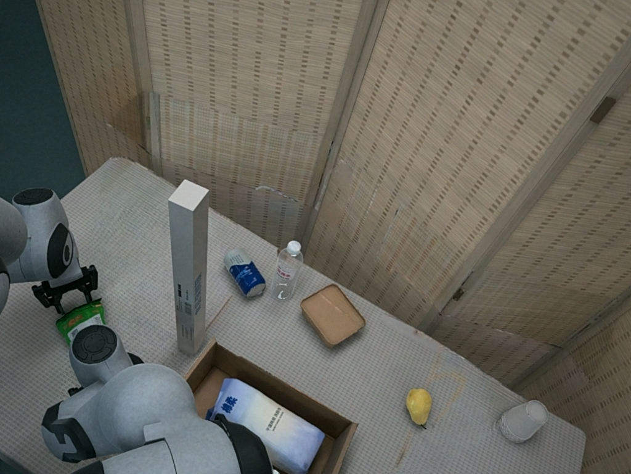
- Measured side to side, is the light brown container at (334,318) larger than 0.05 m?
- Yes
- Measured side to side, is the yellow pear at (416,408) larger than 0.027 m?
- Yes
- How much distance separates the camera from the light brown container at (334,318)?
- I'd estimate 1.31 m.
